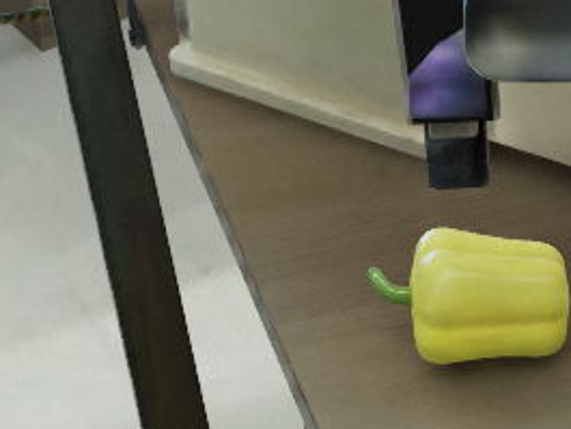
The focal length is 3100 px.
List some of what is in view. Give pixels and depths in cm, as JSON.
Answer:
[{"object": "yellow pepper", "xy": [483, 281], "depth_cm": 114.5}]

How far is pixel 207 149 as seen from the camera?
130.8cm

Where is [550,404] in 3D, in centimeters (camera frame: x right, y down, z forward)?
(9.8, 7.0, 114.4)

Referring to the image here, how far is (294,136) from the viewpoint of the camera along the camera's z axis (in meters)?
1.310

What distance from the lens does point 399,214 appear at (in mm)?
1255

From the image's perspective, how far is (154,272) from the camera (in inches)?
57.13

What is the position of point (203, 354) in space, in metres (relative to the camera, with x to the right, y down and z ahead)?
(-0.063, 0.108, 2.392)

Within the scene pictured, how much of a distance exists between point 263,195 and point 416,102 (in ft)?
0.794

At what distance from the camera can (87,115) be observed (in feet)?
4.756

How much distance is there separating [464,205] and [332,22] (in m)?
0.097

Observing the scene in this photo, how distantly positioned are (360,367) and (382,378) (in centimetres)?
1.1

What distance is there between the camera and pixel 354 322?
119.7 centimetres

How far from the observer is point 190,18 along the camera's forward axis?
1336 millimetres

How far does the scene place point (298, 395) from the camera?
3.842 feet
